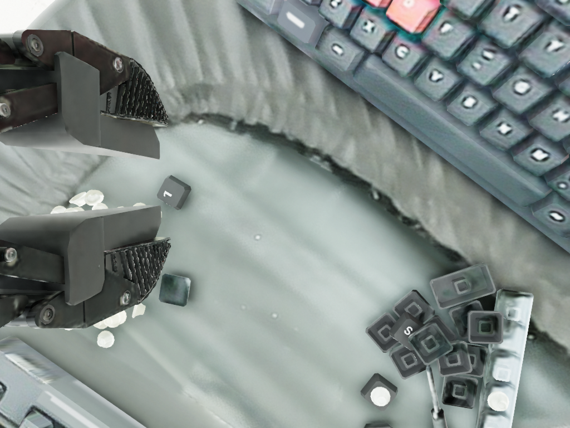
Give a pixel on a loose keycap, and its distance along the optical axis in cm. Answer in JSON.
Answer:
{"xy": [480, 278], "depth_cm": 20.5}

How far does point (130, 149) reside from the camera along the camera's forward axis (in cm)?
15.7

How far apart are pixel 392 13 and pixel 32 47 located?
13.6cm

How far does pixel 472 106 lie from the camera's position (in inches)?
6.60

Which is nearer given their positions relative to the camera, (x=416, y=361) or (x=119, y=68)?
(x=119, y=68)

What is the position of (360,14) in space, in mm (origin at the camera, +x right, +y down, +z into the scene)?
(34, -90, 169)

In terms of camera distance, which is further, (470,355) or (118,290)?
(470,355)

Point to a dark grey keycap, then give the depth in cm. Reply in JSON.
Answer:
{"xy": [177, 194], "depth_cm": 21.8}

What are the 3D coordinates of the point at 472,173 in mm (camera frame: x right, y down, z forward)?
(99, -22, 196)

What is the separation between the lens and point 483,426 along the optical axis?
8.22 inches

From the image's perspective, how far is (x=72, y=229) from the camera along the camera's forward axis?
116mm

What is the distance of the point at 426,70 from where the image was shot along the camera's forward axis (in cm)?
16.8

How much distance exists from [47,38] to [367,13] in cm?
12.9

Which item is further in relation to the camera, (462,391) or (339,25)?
(462,391)

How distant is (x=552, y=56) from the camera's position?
0.456ft

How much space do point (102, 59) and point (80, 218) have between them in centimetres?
5.7

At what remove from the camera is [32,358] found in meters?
0.234

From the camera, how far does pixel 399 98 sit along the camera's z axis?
0.185m

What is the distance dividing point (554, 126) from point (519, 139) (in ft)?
0.047
